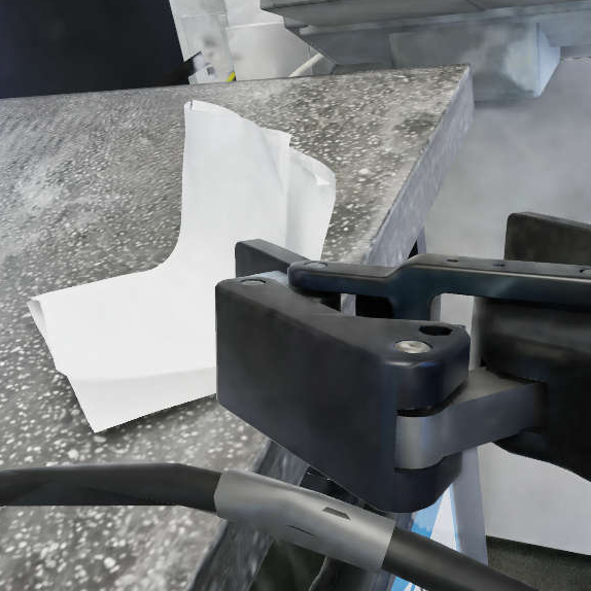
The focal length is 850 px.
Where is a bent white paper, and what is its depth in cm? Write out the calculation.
Location: (101, 341)
Edge pixels: (78, 401), (292, 134)
Span in the image = √((292 − 78)² + (401 − 134)²) = 342 px
Physical span ≈ 11.8 cm
Depth = focal length × physical span ÷ span in the image = 850 × 11.8 ÷ 342 = 29.3 cm
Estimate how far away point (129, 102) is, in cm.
58.5
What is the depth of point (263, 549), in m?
0.274
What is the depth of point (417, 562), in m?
0.100
